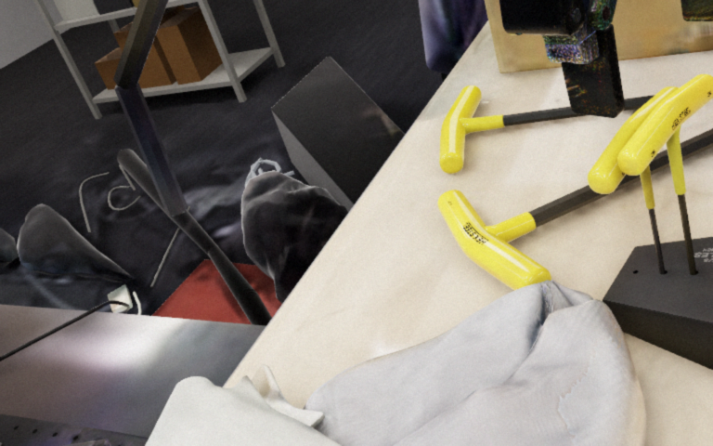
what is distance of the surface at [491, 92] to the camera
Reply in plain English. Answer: From where the picture was taken, the surface at [491, 92] is about 704mm away.
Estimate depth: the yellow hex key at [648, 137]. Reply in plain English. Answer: From where the picture was taken, the yellow hex key at [648, 137] is about 331mm away.
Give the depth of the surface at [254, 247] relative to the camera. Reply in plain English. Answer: The surface at [254, 247] appears at a camera distance of 2083mm.
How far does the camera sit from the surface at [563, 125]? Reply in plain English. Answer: Along the camera's viewing axis, the surface at [563, 125] is 609mm out.
